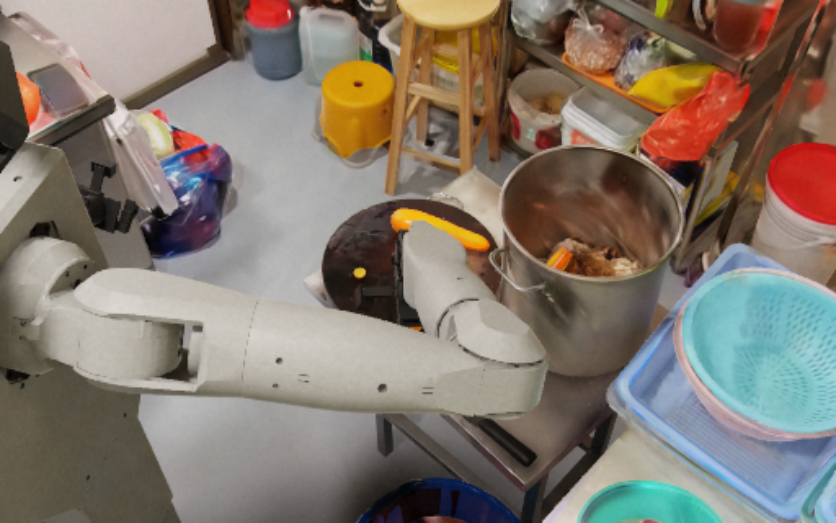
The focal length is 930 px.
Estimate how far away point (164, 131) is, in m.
2.857
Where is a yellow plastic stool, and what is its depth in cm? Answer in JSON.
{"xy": [351, 90], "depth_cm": 302.0}
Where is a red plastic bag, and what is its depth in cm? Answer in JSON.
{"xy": [714, 113], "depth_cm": 227.4}
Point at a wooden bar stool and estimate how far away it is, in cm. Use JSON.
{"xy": [446, 17], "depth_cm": 246.7}
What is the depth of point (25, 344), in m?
0.993
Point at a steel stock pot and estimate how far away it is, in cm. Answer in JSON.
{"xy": [611, 206], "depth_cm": 175.3}
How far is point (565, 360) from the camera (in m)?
1.660
